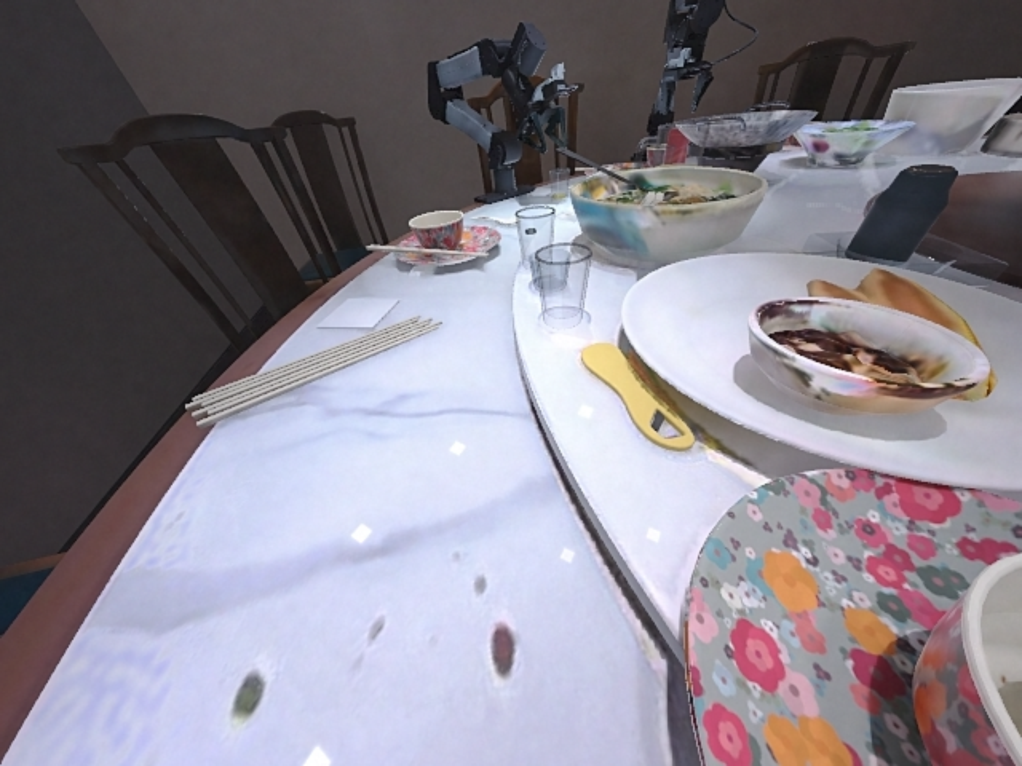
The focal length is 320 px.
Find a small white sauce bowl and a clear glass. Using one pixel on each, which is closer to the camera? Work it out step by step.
Small white sauce bowl: pixel (796, 342), depth ~ 23.0 cm
Clear glass: pixel (559, 286), depth ~ 30.5 cm
Compare the depths: 23.0 < 30.5
Closer to the camera: small white sauce bowl
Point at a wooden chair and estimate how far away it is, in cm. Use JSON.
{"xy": [209, 197], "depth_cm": 82.6}
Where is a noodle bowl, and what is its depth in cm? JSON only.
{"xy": [722, 208], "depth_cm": 37.0}
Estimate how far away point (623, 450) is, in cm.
22.1
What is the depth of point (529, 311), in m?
0.378
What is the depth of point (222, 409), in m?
0.336
